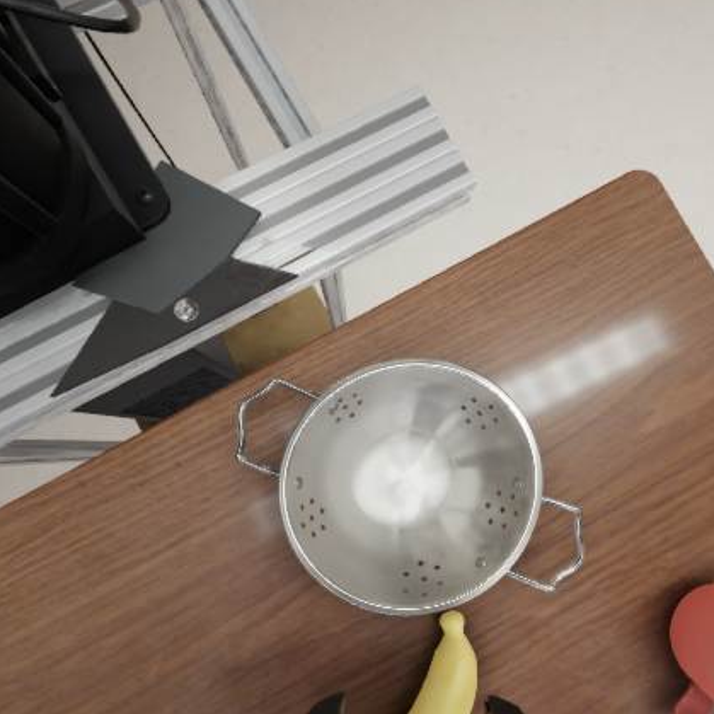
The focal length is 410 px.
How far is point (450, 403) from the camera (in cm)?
18.5
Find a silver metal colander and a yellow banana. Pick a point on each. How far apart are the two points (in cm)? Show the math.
Silver metal colander: at (379, 505), depth ≈ 19.1 cm
Yellow banana: at (443, 694), depth ≈ 17.3 cm
Difference in the image plane ≈ 8.1 cm
Depth difference = 19.1 - 17.3 = 1.8 cm
Straight-line distance = sqrt(difference in the image plane^2 + depth difference^2) = sqrt(8.1^2 + 1.8^2) = 8.3 cm
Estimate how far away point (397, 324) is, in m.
0.203
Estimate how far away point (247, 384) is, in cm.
19.6
